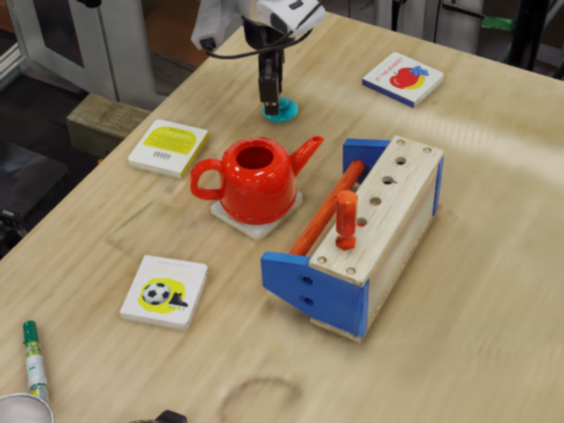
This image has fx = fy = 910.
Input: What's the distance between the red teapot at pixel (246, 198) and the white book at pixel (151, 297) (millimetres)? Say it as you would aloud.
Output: one hundred eighty-one millimetres
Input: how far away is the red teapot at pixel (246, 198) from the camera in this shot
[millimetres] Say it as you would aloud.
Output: one thousand two hundred twelve millimetres
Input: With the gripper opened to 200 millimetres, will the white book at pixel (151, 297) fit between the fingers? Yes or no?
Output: yes
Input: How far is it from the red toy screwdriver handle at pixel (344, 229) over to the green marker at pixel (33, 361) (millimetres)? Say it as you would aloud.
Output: four hundred ten millimetres
